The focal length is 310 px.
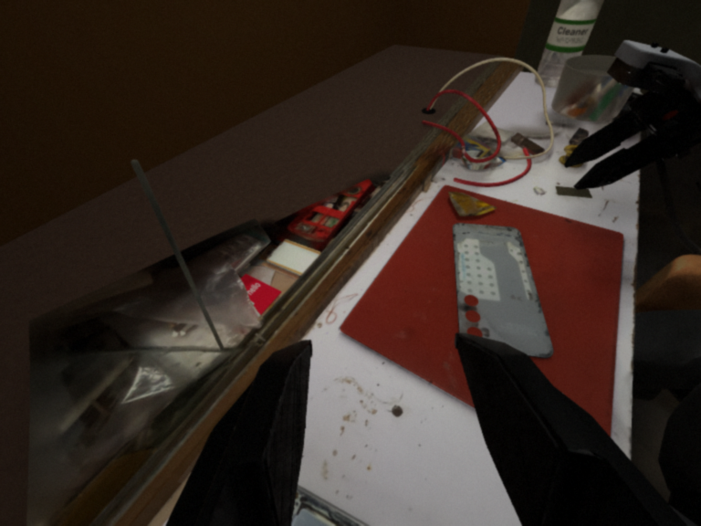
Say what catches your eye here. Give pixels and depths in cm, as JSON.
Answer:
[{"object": "red mat", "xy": [415, 320], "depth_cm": 27.9}, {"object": "yellow packet", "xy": [471, 208], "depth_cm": 37.4}, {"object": "grey phone back cover", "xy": [501, 261], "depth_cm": 32.1}, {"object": "red cable", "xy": [464, 182], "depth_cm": 42.3}]

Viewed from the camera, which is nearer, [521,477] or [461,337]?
[521,477]

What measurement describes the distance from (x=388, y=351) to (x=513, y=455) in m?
0.196

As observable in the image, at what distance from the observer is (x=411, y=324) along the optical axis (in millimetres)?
277

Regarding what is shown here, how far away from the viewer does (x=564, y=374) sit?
240 mm

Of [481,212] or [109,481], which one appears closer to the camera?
[109,481]

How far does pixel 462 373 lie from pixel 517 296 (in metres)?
0.100

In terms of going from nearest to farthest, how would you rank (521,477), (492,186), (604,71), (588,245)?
(521,477), (588,245), (492,186), (604,71)

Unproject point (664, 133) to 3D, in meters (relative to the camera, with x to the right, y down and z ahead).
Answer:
(0.287, -0.118, 0.286)

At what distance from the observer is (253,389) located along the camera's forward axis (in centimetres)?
6.8

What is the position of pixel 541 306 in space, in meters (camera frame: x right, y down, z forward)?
(0.173, 0.039, 0.284)

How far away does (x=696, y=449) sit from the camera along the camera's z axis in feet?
0.767

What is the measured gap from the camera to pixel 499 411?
7.3 centimetres

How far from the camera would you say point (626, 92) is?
49.9cm

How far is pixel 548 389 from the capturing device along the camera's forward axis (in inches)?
2.48

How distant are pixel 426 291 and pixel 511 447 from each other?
0.236 meters

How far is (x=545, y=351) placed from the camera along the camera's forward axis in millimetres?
253

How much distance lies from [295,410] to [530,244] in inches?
13.36
